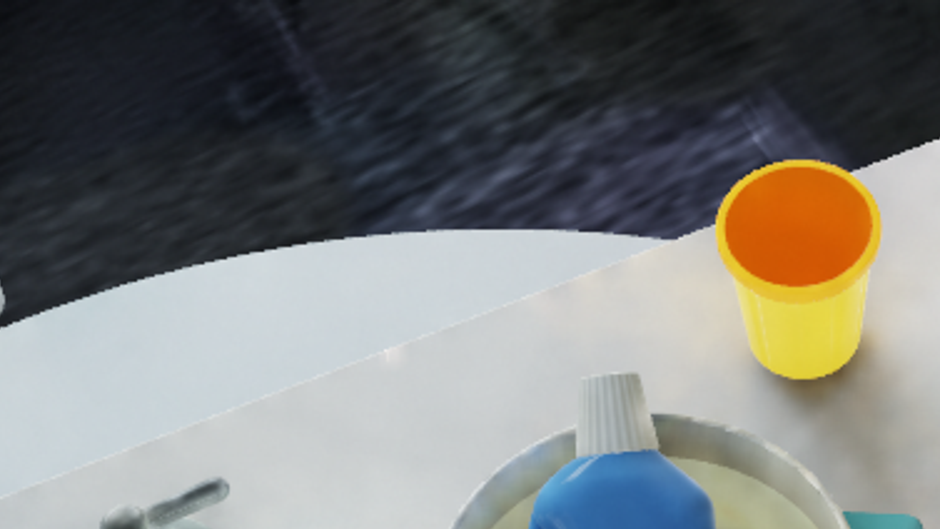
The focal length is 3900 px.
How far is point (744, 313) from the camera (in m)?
1.22
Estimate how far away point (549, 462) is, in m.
1.14
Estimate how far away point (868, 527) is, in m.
1.11
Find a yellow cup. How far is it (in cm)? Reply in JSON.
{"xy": [826, 225], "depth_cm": 122.8}
